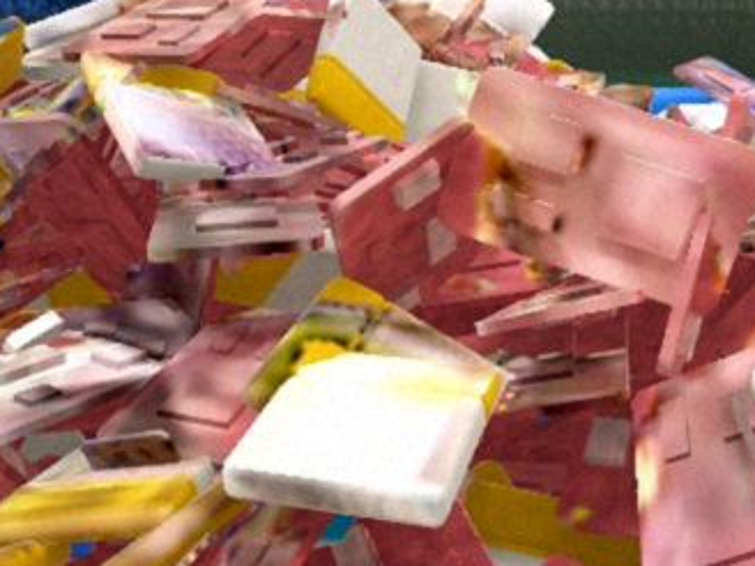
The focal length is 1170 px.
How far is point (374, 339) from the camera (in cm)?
11.2
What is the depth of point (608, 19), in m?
0.44
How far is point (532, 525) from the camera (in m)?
0.12
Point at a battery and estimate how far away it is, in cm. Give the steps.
Pixel: (413, 442)
Opposite edges: (258, 417), (474, 449)
Apparent size = √((474 - 258)² + (449 - 417)²) = 218 px
Actual size ≈ 1.9 cm
Depth = focal length · actual size / apparent size = 1170 · 1.9 / 218 = 10.2 cm
